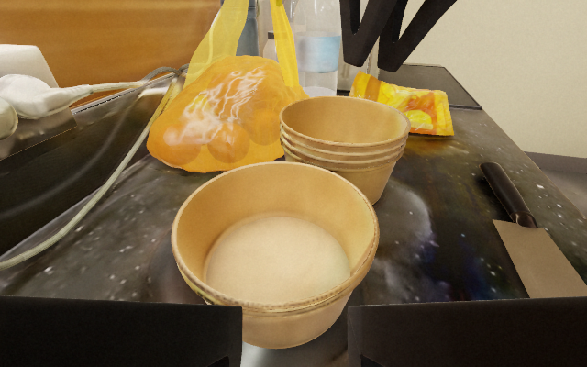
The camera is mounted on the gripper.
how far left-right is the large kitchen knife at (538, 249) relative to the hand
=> Right 22.8 centimeters.
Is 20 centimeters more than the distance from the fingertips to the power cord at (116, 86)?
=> No.
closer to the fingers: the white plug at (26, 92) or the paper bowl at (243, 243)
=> The paper bowl.
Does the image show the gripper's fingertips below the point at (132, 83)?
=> Yes.
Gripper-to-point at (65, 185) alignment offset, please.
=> Left 25.1 centimeters and up 5.5 centimeters.
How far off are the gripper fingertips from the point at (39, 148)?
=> Roughly 32.1 centimeters.
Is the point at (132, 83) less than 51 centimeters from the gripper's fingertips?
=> Yes.
